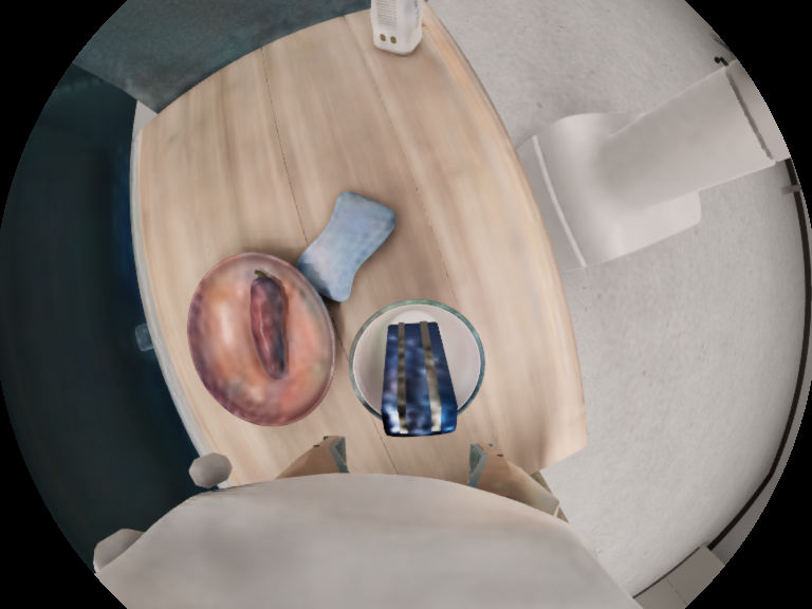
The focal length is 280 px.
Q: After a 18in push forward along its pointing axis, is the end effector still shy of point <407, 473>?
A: no
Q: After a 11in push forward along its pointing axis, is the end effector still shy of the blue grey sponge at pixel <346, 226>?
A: no
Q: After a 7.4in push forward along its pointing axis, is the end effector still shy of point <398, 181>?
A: no
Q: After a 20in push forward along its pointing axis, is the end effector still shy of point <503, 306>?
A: no
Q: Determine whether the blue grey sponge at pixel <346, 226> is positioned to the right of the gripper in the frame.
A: no
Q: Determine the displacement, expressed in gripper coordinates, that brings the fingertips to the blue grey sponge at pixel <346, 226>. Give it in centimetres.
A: Move 6.7cm to the left, 19.7cm up and 12.9cm forward.
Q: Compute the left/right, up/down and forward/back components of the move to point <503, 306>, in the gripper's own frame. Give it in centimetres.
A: The hand-frame displacement from the fingertips to point <503, 306> is 11.9cm to the right, 11.1cm up and 16.4cm forward.
